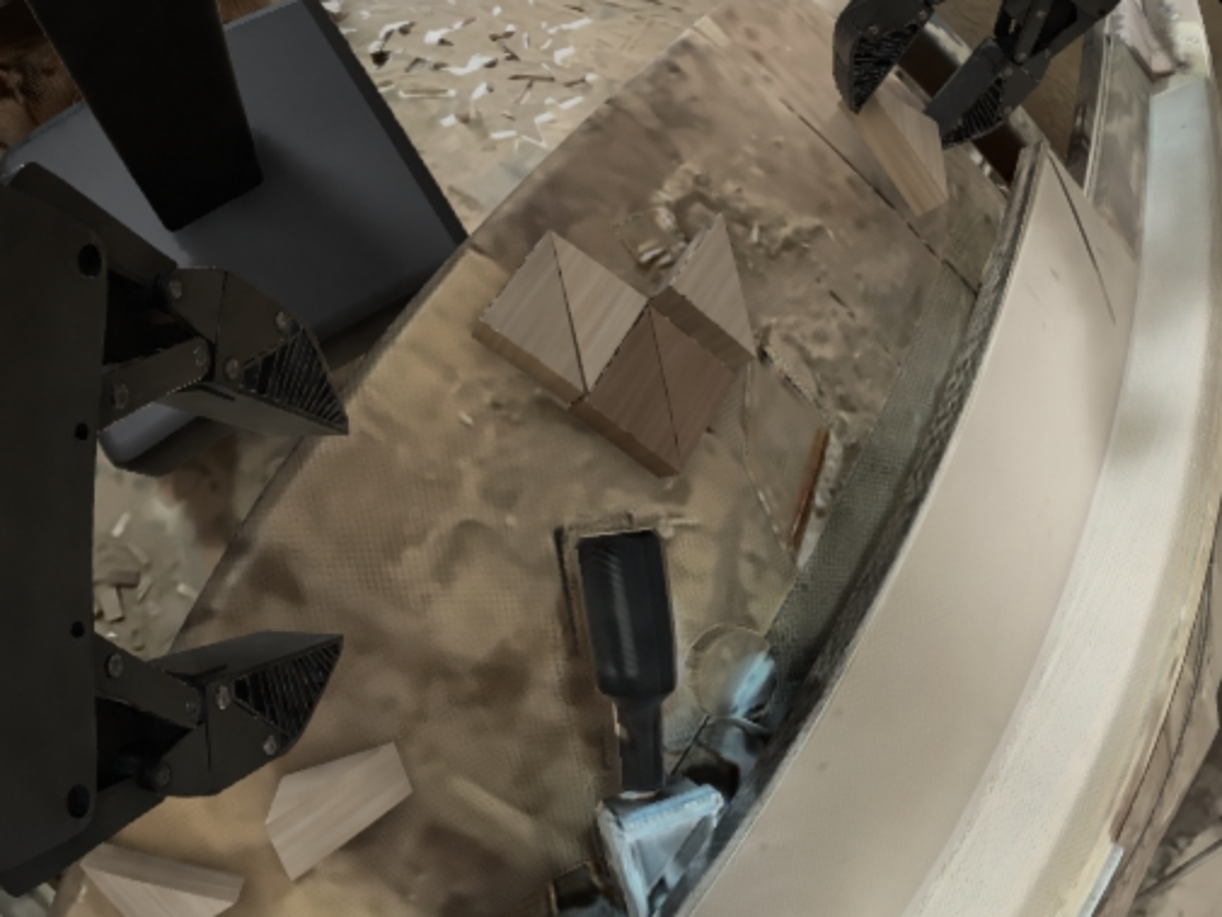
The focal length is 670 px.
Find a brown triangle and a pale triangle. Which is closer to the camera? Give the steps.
Brown triangle: at (618, 417), depth ~ 26.0 cm
Pale triangle: at (182, 891), depth ~ 21.7 cm
Depths: 21.7 < 26.0
Closer to the camera: pale triangle
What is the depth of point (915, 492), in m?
0.245
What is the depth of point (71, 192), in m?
0.073
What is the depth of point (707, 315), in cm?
27.0
